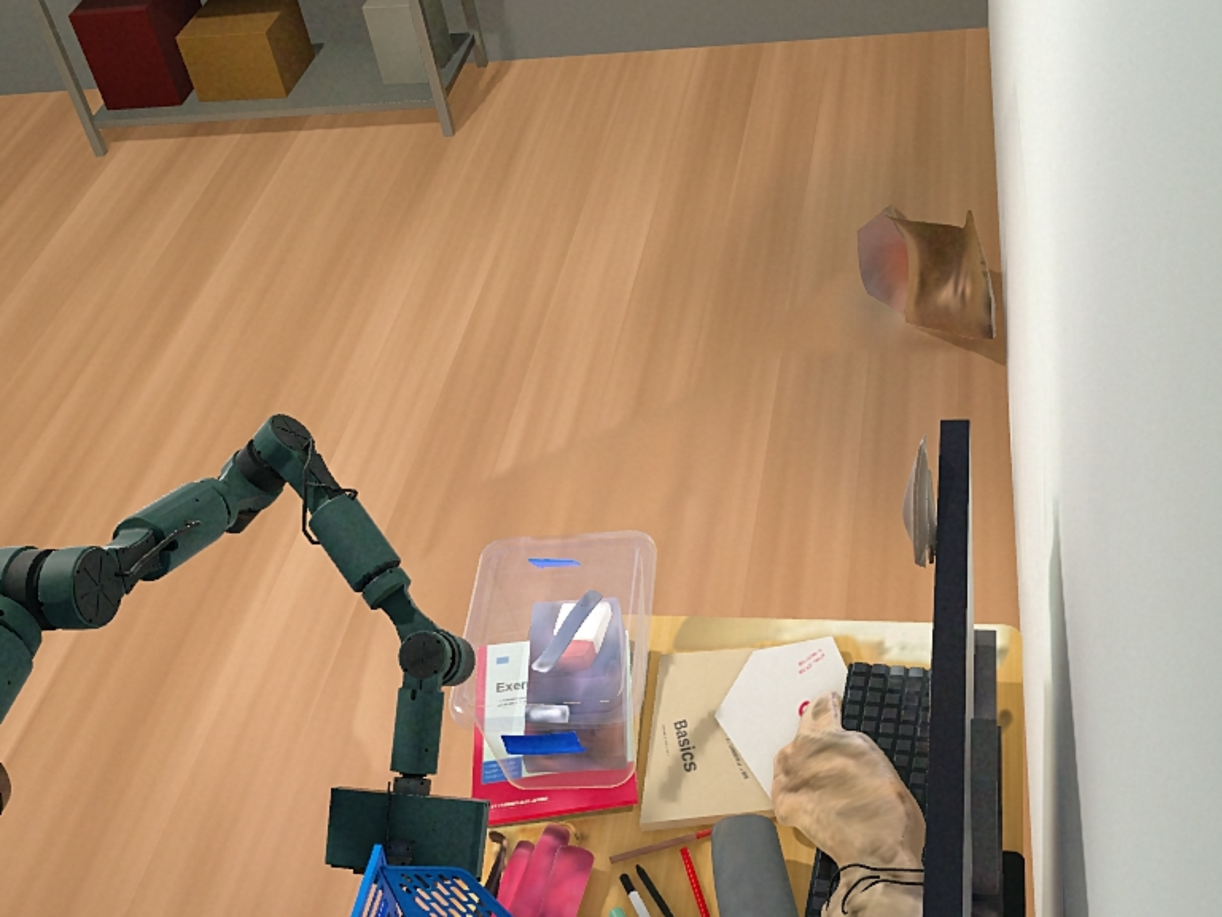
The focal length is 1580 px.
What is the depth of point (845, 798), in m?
1.631
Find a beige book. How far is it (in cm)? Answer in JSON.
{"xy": [723, 761], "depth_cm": 176.4}
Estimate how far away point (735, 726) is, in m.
1.791
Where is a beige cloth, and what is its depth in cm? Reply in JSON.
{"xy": [867, 825], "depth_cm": 159.8}
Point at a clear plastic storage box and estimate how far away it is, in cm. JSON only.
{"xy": [509, 747], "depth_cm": 167.4}
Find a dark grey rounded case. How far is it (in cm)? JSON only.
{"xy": [748, 889], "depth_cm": 156.4}
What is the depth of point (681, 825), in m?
1.722
